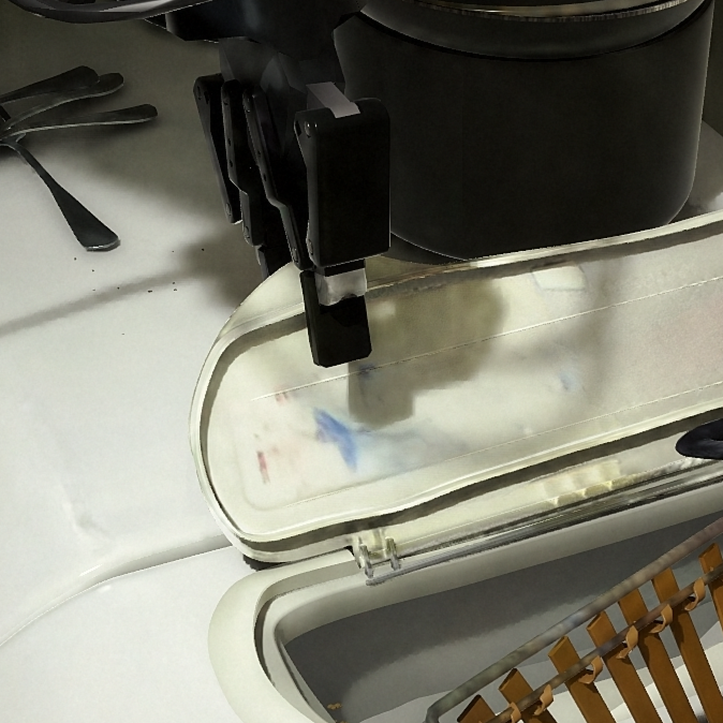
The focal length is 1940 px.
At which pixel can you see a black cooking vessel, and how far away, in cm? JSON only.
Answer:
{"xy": [649, 25], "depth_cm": 85.9}

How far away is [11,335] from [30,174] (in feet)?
0.474

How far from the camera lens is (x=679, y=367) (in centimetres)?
80.2

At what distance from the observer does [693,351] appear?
2.639 feet

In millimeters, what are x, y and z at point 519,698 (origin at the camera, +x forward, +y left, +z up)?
(584, -48, -101)

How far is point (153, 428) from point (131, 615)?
0.386 ft

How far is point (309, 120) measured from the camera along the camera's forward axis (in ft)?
2.129

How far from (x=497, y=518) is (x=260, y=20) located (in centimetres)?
22.7

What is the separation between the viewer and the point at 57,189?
973 mm

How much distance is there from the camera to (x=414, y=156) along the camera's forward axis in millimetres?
906

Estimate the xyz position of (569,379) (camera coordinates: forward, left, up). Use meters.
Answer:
(0.786, -0.084, -0.007)

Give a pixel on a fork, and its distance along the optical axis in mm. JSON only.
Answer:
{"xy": [83, 222], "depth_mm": 957}

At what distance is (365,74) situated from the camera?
0.906 metres

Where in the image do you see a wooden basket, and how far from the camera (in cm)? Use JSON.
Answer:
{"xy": [589, 702], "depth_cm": 60.1}

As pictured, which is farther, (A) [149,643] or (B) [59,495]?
(B) [59,495]

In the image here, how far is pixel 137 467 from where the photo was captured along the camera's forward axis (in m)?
0.810

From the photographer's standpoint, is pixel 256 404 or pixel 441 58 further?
pixel 441 58

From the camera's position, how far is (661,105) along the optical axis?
2.941ft

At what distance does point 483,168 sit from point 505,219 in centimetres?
2.9

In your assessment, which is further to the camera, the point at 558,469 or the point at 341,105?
the point at 558,469

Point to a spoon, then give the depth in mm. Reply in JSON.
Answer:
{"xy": [35, 89], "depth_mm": 1047}
